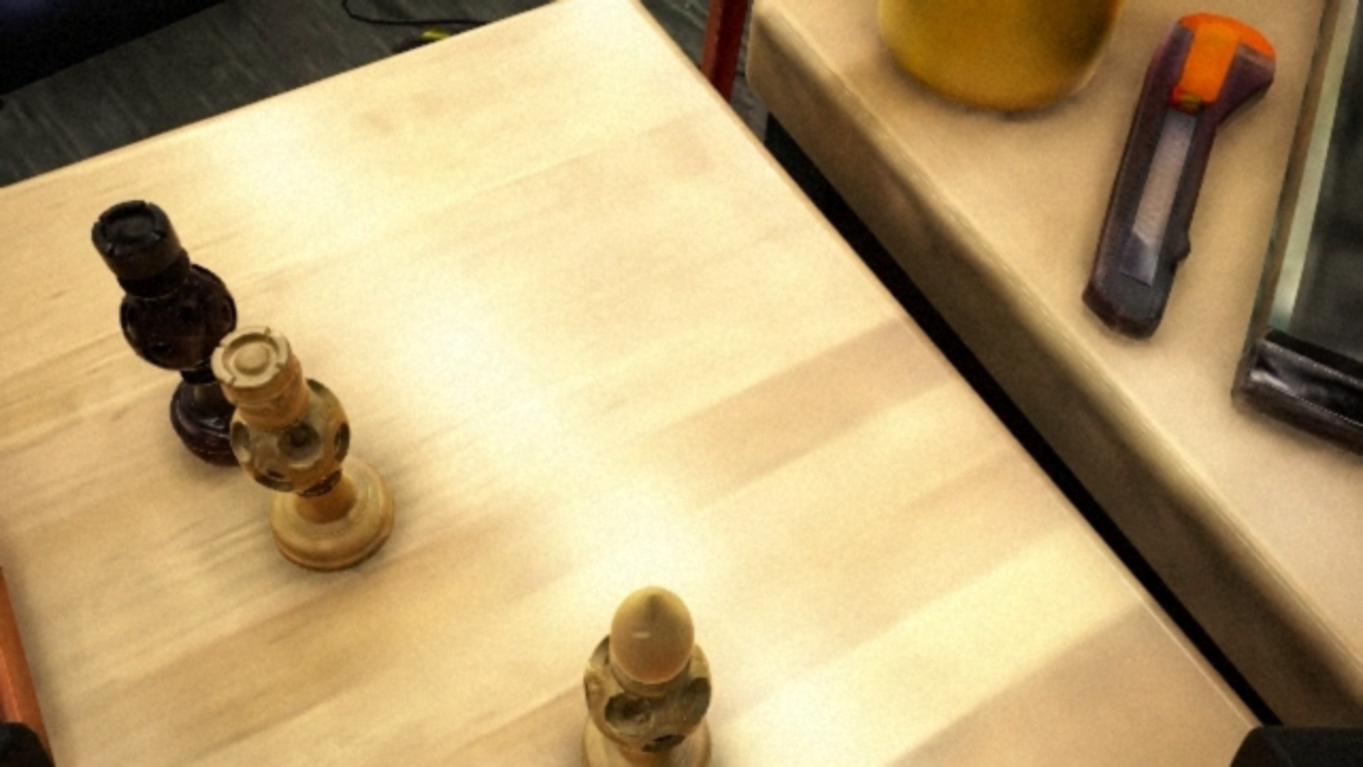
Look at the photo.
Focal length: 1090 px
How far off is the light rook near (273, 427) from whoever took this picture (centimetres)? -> 23 centimetres.
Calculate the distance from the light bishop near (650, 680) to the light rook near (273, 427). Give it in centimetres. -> 10 centimetres.
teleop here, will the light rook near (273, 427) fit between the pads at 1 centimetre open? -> No.
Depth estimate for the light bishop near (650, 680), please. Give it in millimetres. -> 192 millimetres.
